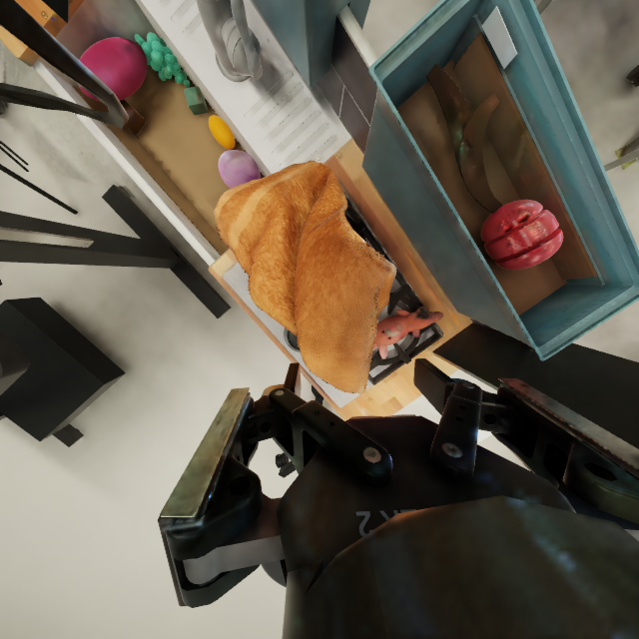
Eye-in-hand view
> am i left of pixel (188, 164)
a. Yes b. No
b
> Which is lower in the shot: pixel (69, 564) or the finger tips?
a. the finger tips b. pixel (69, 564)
b
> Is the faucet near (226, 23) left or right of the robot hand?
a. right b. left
b
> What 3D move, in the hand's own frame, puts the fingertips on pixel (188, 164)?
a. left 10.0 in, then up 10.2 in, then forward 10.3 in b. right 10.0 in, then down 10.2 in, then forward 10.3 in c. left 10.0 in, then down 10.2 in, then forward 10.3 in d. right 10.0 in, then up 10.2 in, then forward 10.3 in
a
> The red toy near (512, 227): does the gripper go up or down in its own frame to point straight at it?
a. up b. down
a
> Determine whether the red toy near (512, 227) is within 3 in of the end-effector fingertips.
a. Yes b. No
b
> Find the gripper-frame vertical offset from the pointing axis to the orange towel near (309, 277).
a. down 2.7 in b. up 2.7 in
b
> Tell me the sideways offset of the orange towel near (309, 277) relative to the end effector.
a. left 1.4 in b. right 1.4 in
a
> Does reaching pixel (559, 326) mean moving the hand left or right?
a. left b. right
b
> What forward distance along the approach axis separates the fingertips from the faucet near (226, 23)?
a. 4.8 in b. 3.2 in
a
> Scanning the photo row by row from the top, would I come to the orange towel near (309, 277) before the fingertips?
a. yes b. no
a
